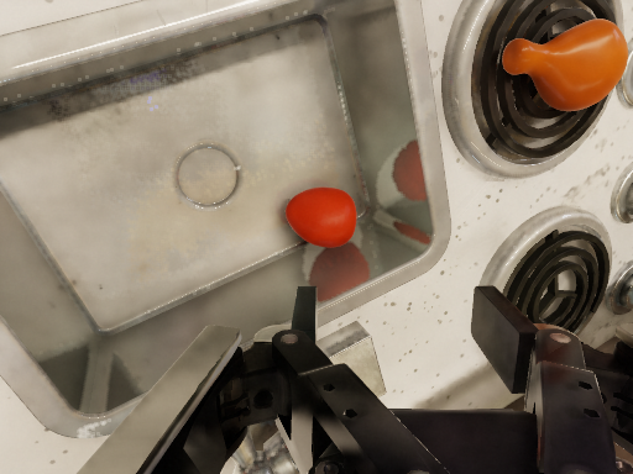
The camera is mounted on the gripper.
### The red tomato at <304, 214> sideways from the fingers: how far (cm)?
3.9 cm left

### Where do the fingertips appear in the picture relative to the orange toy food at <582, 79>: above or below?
below

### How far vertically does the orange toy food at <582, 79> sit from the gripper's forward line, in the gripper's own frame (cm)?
8.5 cm up

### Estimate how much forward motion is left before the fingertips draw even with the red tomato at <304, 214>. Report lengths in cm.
11.6 cm

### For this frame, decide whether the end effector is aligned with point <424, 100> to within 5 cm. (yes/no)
no

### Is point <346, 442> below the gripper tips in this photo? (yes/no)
yes

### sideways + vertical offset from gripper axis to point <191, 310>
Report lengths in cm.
11.4 cm left / 5.7 cm down

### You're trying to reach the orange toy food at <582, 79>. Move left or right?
right

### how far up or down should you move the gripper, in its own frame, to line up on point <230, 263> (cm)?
3.4 cm down

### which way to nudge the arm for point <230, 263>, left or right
left

